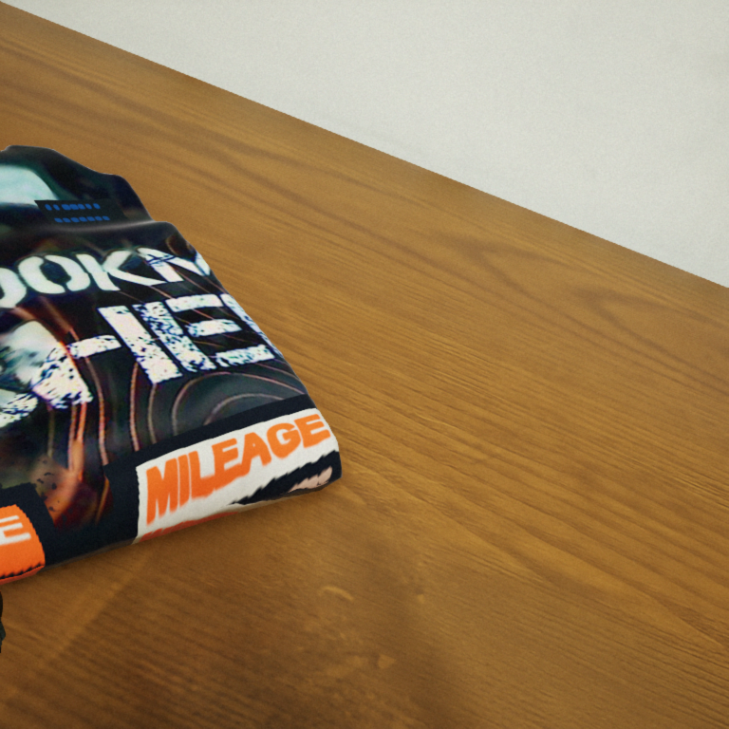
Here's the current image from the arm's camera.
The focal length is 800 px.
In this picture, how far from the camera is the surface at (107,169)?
0.479 m
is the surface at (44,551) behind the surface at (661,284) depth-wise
nope
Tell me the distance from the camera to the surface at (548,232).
0.590 m
